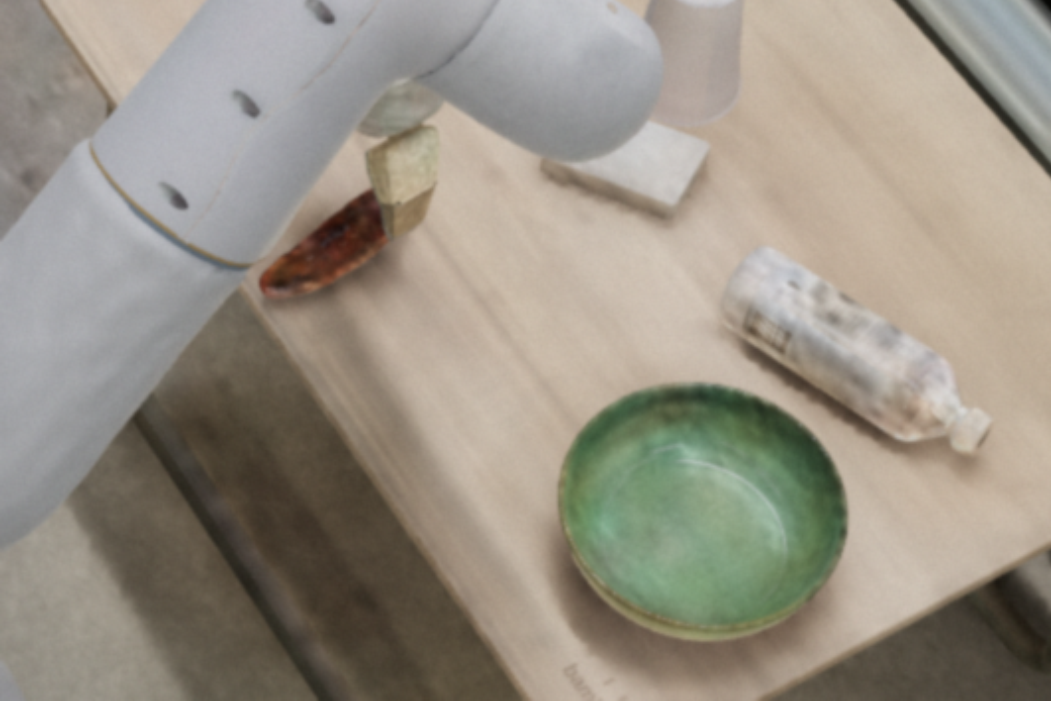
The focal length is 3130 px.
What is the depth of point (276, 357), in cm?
279.4
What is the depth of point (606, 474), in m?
2.20
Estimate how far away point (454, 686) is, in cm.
262.1
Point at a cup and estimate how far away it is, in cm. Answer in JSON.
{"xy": [709, 46], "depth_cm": 236.2}
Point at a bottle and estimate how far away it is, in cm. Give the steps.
Position in the image: (907, 387)
Edges: (730, 275), (961, 424)
Span in pixels = sqrt((961 - 730)**2 + (424 - 275)**2) = 275 px
Real span ~ 19.8 cm
Depth = focal length * real span / span in pixels = 3130 * 19.8 / 275 = 225.4 cm
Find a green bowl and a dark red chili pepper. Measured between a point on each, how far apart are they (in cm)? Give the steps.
Green bowl: pixel (656, 535), depth ~ 218.3 cm
Dark red chili pepper: pixel (291, 274), depth ~ 226.5 cm
Gap across the image ~ 32.0 cm
Depth gap = 226.5 - 218.3 = 8.2 cm
Total distance = sqrt(gap across the image**2 + depth gap**2) = sqrt(32.0**2 + 8.2**2) = 33.0 cm
